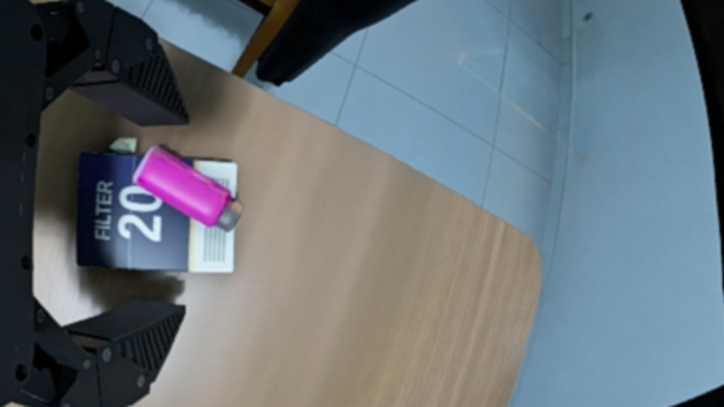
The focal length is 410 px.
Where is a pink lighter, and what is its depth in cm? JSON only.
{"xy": [164, 184], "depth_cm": 18.5}
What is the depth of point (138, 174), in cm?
18.1
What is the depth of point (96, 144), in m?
0.202
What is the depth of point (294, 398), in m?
0.226
